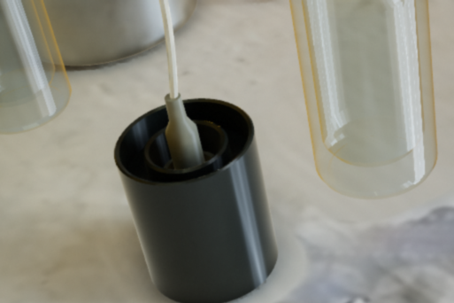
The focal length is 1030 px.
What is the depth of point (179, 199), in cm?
22.0
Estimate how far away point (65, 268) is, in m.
0.261
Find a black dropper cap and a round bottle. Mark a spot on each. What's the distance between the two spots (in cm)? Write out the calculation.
Black dropper cap: at (211, 185), depth ≈ 21.9 cm
Round bottle: at (11, 42), depth ≈ 29.4 cm
Gap in the image plane ≈ 7.0 cm
Depth gap = 29.4 − 21.9 = 7.5 cm
Straight-line distance = √(gap in the image plane² + depth gap²) = √(7.0² + 7.5²) = 10.3 cm
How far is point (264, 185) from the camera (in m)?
0.235
